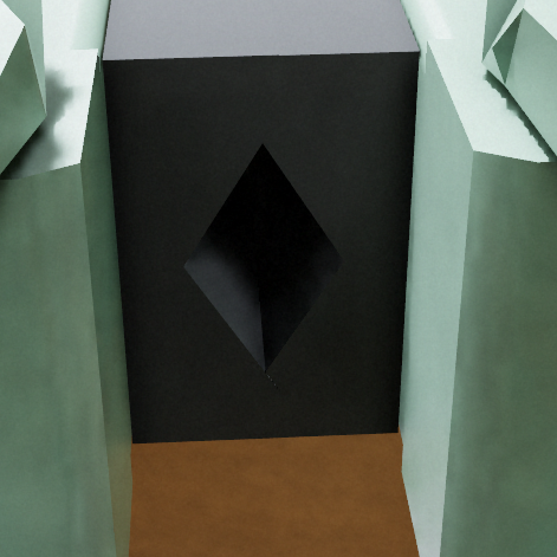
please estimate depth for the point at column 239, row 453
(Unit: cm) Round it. Estimated at 17 cm.
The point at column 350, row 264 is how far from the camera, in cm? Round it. 6 cm from the camera.
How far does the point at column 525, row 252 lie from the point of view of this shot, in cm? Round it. Somewhere near 4 cm.
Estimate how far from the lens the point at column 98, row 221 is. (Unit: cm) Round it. Depth: 5 cm.
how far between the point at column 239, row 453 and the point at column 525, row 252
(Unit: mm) Just about 130 mm.
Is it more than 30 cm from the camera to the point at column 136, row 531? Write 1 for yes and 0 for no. 0
